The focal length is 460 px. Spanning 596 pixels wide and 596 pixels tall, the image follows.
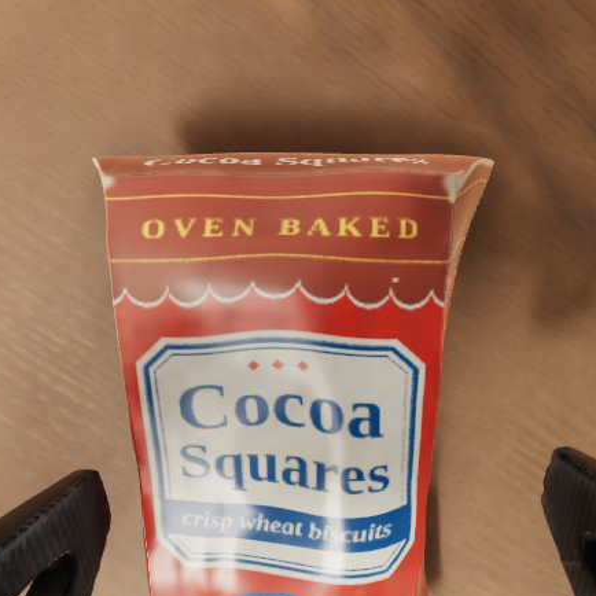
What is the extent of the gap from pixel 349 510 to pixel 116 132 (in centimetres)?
10.3

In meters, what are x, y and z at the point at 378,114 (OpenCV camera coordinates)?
(0.020, -0.046, 0.116)

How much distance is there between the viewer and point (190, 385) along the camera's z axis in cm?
8.0

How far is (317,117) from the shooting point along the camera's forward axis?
0.116m

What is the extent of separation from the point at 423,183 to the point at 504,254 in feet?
0.207

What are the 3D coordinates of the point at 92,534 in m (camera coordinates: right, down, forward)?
(-0.040, 0.046, 0.091)

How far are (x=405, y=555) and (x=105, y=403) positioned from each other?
9.1 cm

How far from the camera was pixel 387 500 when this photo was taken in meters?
0.081

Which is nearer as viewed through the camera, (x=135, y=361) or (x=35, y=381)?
(x=135, y=361)

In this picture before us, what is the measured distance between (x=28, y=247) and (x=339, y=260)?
0.309 ft

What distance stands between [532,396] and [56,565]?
0.399 ft

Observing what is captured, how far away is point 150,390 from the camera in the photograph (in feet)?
0.265

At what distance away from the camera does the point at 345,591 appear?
0.084 m

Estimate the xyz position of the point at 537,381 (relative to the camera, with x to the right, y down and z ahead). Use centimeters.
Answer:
(6.9, 2.4, 13.0)

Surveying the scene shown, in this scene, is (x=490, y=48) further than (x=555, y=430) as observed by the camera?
No

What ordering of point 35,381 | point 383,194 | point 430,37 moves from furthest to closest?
point 35,381 → point 430,37 → point 383,194

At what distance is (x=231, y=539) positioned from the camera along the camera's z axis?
0.088 meters

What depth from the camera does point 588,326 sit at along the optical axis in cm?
12.7

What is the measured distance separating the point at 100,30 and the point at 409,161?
8.6 centimetres

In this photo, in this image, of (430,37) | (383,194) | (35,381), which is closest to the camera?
(383,194)

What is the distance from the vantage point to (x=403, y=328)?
7.5 centimetres

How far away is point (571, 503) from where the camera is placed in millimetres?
84

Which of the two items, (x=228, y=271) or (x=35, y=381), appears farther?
(x=35, y=381)
